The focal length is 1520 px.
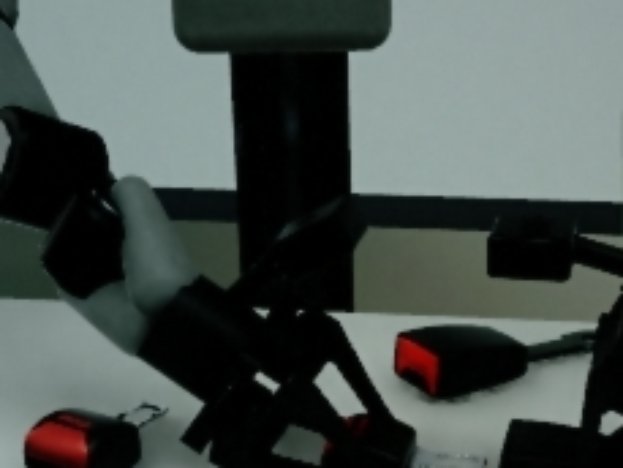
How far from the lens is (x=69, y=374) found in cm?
98.3

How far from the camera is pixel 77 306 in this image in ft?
2.77

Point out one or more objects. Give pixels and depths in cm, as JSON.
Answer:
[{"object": "black buckle tongue clip", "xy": [379, 439], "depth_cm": 80.8}, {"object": "black buckle receiver", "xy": [450, 349], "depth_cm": 91.3}]

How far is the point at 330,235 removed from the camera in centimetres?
76.7

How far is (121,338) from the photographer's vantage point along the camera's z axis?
2.676 ft

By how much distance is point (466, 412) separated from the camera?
2.975ft

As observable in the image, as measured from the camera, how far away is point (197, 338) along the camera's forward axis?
0.80 m

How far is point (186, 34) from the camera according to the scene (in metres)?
1.18
